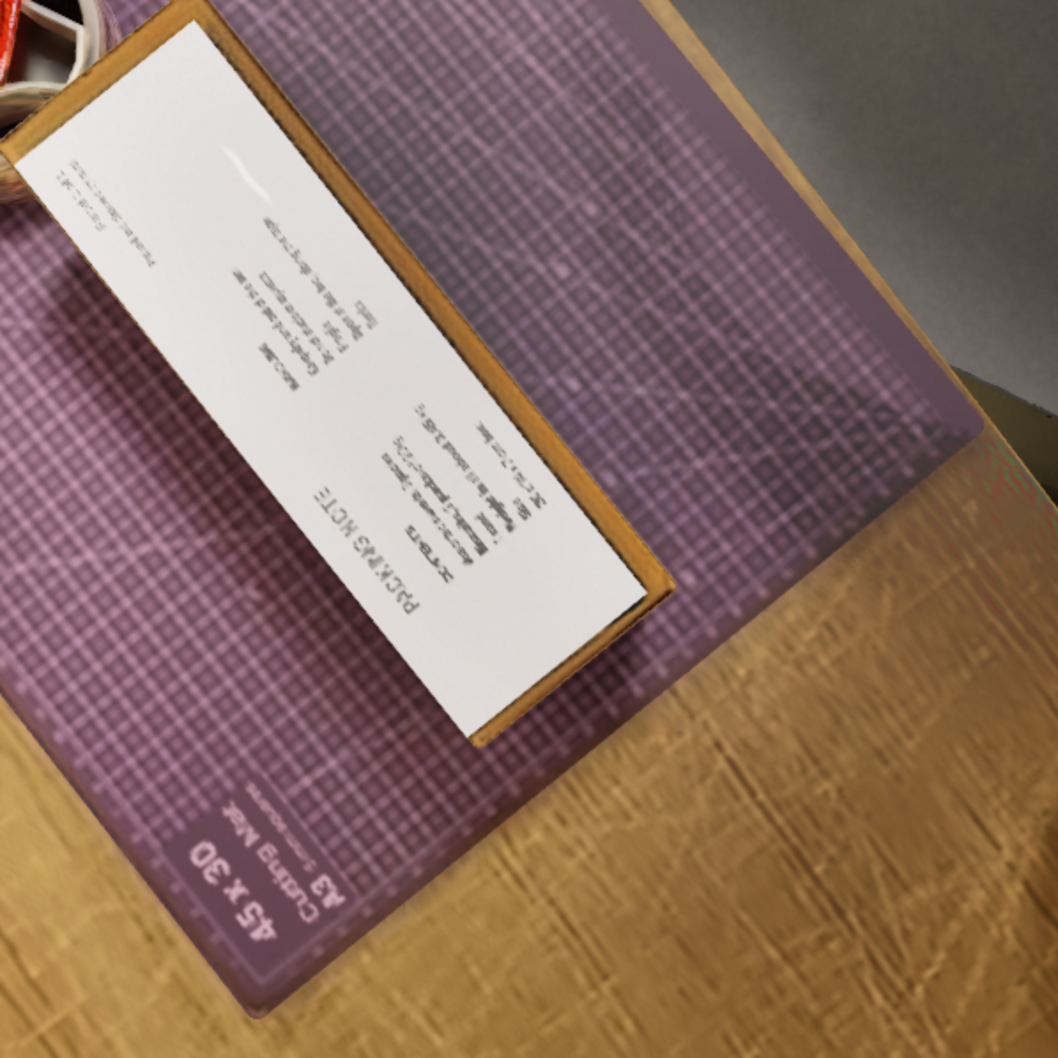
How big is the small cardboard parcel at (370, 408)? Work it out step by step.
True size ≈ 20.2 cm
Edges: (94, 63), (578, 668)
Size in the image = √((578 - 94)² + (668 - 63)²) = 775 px
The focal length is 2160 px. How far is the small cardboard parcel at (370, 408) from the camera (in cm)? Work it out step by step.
Distance from the camera = focal length × true size / size in the image = 2160 × 20.2 / 775 = 56.3 cm
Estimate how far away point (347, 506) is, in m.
0.558
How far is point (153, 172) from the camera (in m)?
0.566
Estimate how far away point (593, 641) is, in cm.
55.4
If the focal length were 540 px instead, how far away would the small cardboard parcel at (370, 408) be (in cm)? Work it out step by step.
Distance from the camera = focal length × true size / size in the image = 540 × 20.2 / 775 = 14.1 cm
